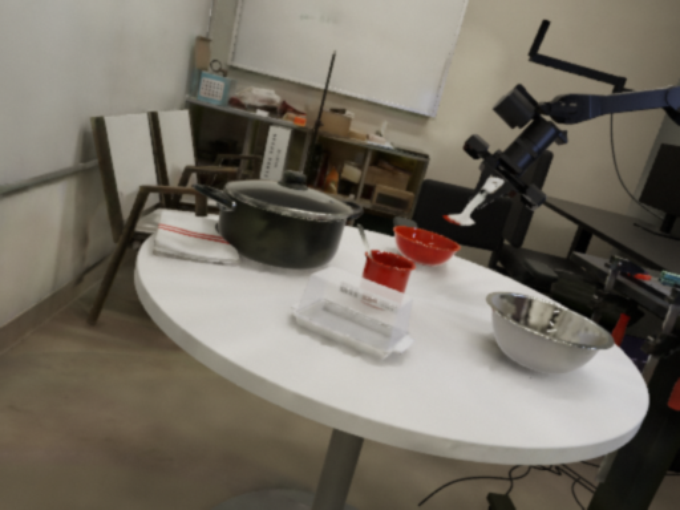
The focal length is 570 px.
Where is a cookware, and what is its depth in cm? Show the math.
Location: (294, 195)
Edge pixels: (229, 180), (345, 203)
Apparent size = √((345 − 229)² + (203 − 180)²) = 118 px
Real size ≈ 23.1 cm
Distance = focal length × real size ÷ apparent size = 570 × 23.1 ÷ 118 = 111.6 cm
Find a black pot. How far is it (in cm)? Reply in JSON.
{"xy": [243, 221], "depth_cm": 100.5}
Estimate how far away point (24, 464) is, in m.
1.421
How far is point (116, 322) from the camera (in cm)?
223.0
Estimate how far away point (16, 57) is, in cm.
153.8
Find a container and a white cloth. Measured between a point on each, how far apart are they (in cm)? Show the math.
Container: pixel (360, 320), depth ≈ 77.9 cm
White cloth: pixel (194, 246), depth ≈ 97.7 cm
Gap in the image plane ≈ 29.9 cm
Depth gap = 97.7 − 77.9 = 19.8 cm
Straight-line distance = √(gap in the image plane² + depth gap²) = √(29.9² + 19.8²) = 35.9 cm
